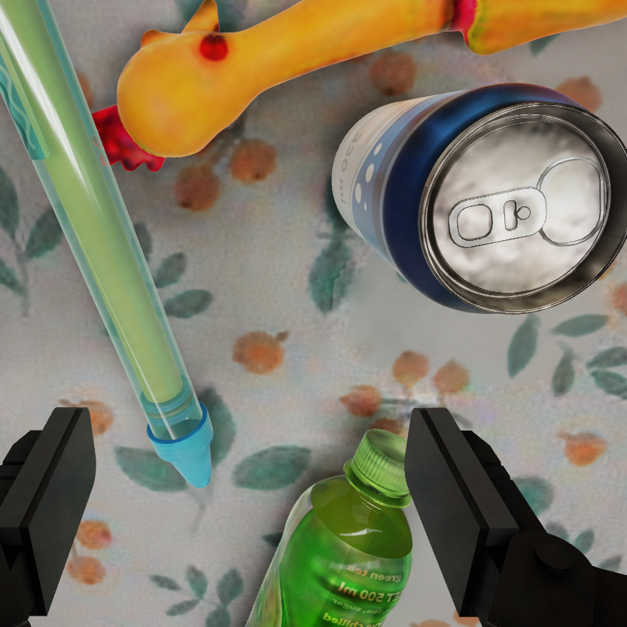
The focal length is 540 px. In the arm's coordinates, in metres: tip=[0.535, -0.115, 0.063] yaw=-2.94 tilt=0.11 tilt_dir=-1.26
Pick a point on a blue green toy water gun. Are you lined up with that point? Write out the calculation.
Blue green toy water gun: pixel (67, 177)
Where the gripper would land: (249, 275)
Offset right in the image ≈ -0.065 m
Offset up in the image ≈ 0.054 m
Image right, in the arm's axes = (cos(yaw), sin(yaw)) = (cos(-2.94), sin(-2.94)) = (-0.980, -0.200)
Image up, in the arm's axes = (-sin(yaw), cos(yaw)) = (0.200, -0.980)
Move = offset right × image right + offset up × image up = -0.065 × (-0.980, -0.200) + 0.054 × (0.200, -0.980) = (0.075, -0.040) m
Goal = tip + move = (0.535, -0.115) + (0.075, -0.040) = (0.610, -0.155) m
Distance to move = √(0.075² + (-0.040)²) = 0.085 m
Lined up (within 0.02 m)? 0.085 ≥ 0.02, so no
